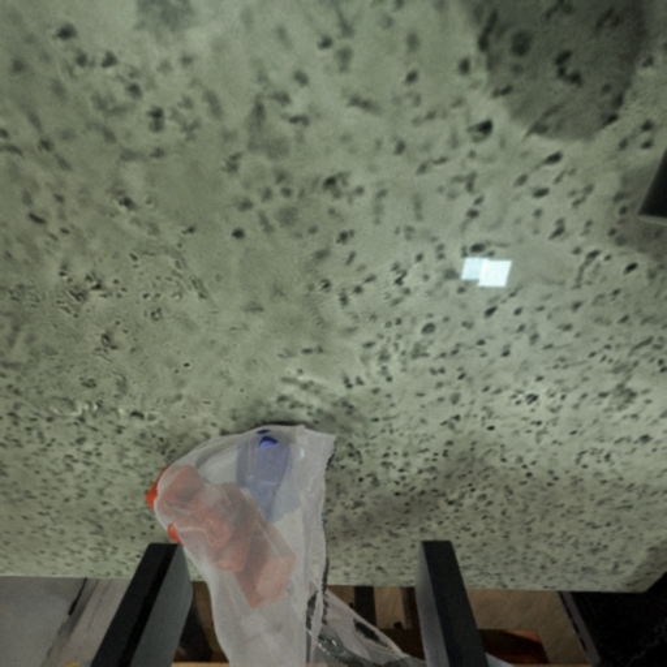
Which one is more in the foreground, the surface at (64,454) or the surface at (77,354)?

the surface at (77,354)

What is the depth value of the surface at (30,327)? Round it.

14 centimetres

From where the camera sits, does the surface at (610,13) lie nearer than the surface at (495,637)?

yes

From where this photo was taken, how far away is the surface at (189,285)? Round it.

13 centimetres

